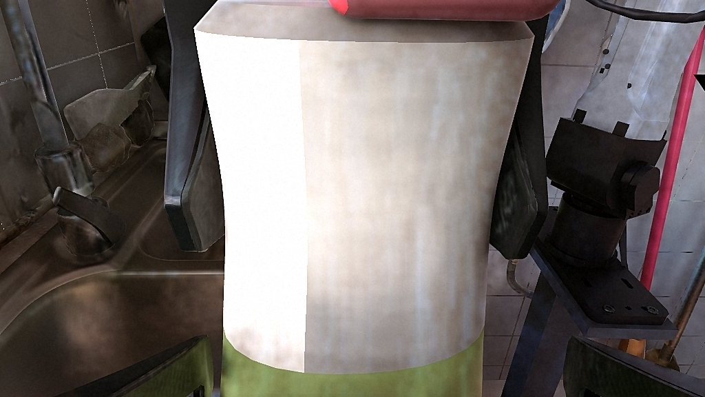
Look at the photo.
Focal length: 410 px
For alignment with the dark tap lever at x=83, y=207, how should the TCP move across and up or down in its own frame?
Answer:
0.235 metres left, then 0.038 metres down
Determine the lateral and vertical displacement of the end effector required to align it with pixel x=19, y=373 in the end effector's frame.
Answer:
0.296 metres left, then 0.177 metres down
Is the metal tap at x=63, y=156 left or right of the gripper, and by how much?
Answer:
0.278 metres left
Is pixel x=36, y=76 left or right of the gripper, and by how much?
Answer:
0.282 metres left
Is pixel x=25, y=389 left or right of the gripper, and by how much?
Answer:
0.295 metres left
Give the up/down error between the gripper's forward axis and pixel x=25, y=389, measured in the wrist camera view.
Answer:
0.194 metres down
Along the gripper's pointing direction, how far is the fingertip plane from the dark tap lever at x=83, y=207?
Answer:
0.243 metres
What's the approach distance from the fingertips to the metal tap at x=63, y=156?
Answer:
0.291 metres
